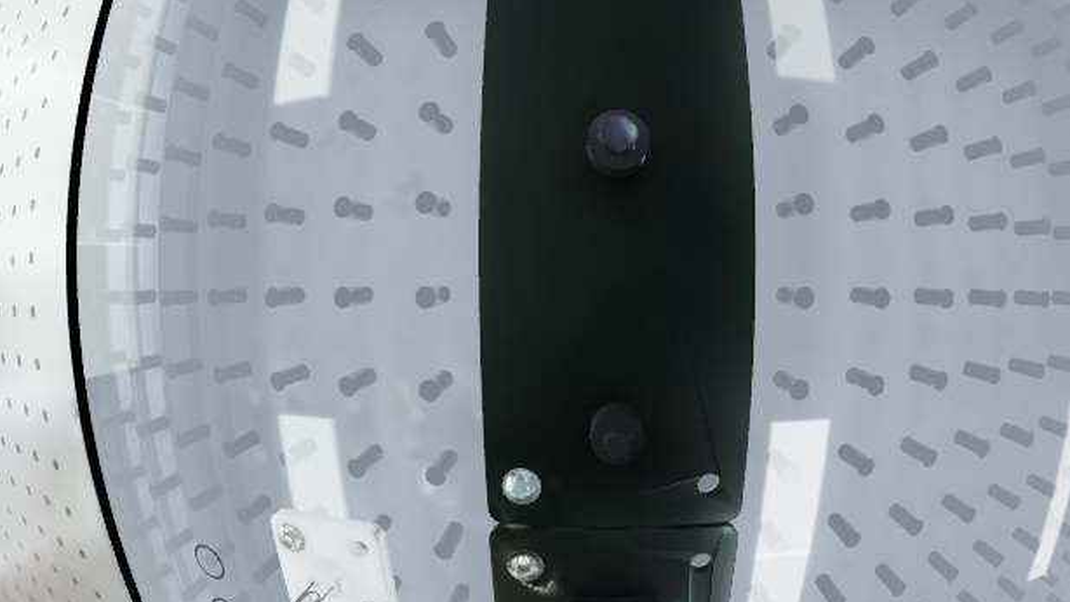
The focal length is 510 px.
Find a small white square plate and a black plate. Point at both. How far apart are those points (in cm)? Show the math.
Small white square plate: pixel (331, 554), depth ≈ 13.0 cm
Black plate: pixel (632, 244), depth ≈ 12.4 cm
Difference in the image plane ≈ 12.8 cm
Depth difference = 13.0 − 12.4 = 0.6 cm
Straight-line distance = √(difference in the image plane² + depth difference²) = √(12.8² + 0.6²) = 12.8 cm
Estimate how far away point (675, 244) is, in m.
0.124
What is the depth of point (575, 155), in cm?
12.3
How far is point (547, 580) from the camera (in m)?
0.130
